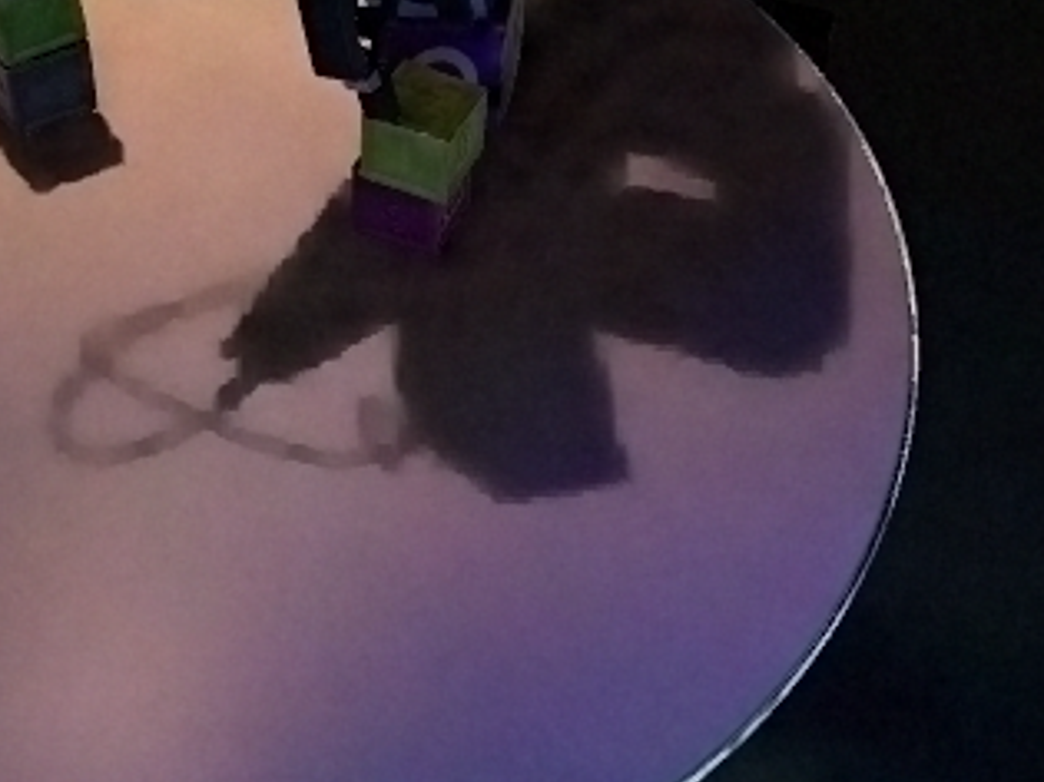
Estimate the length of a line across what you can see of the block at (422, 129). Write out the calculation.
Actual size ≈ 7.2 cm
Opposite edges: (402, 192), (441, 73)
Apparent size = √((441 − 402)² + (192 − 73)²) = 125 px
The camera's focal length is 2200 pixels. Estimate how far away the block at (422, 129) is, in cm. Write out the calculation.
Distance from the camera = focal length × actual size ÷ apparent size = 2200 × 7.2 ÷ 125 = 126.7 cm
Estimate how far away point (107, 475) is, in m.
1.184
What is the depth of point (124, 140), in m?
1.353
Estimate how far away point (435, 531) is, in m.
1.189
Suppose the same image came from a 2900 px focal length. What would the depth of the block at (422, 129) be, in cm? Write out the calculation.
Distance from the camera = focal length × actual size ÷ apparent size = 2900 × 7.2 ÷ 125 = 167.0 cm
